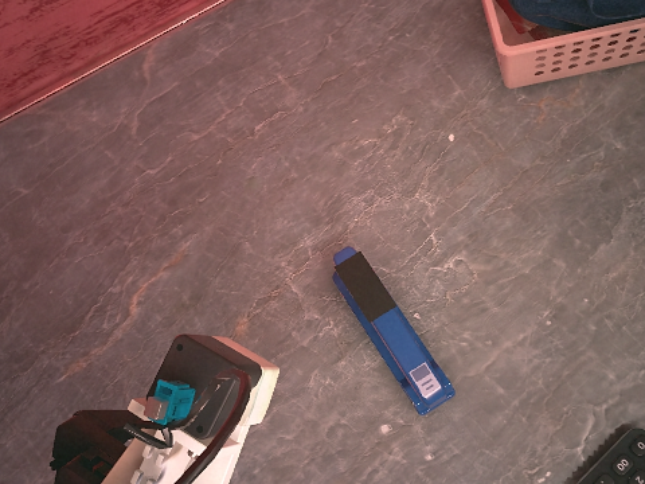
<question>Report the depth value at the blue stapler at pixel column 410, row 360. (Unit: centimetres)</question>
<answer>61.5</answer>
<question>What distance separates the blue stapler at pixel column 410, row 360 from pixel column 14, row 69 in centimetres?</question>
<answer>53.9</answer>
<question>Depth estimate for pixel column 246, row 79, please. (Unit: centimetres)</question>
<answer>79.0</answer>
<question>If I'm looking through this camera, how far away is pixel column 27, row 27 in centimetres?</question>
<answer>76.9</answer>
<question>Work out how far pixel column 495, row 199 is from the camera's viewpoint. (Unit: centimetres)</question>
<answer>69.8</answer>
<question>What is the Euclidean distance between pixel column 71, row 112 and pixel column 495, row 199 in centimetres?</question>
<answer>46.6</answer>
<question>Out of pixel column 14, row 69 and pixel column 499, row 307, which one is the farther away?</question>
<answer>pixel column 14, row 69</answer>
